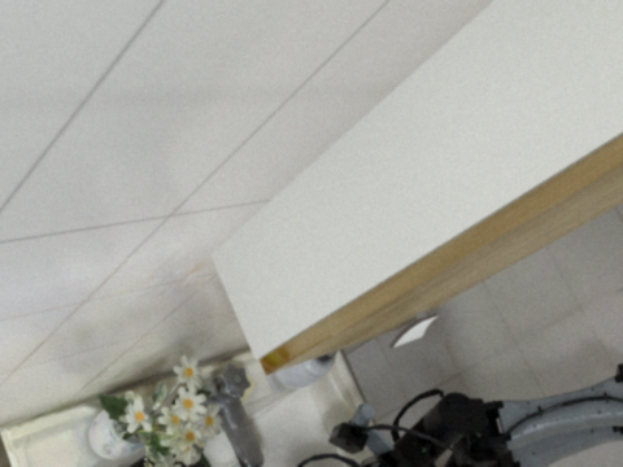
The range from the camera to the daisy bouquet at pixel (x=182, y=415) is 3.6 ft.
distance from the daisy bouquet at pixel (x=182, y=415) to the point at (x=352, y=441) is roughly 0.9 ft
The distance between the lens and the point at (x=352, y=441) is 4.1 ft.
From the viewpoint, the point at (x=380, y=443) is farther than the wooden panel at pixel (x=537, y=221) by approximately 1.9 ft.
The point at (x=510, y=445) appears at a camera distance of 4.2 ft.
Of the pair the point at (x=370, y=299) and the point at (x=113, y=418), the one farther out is the point at (x=113, y=418).
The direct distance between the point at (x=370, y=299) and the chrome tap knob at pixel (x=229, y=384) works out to 1.8 ft.
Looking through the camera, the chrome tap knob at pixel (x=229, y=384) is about 4.1 ft away.
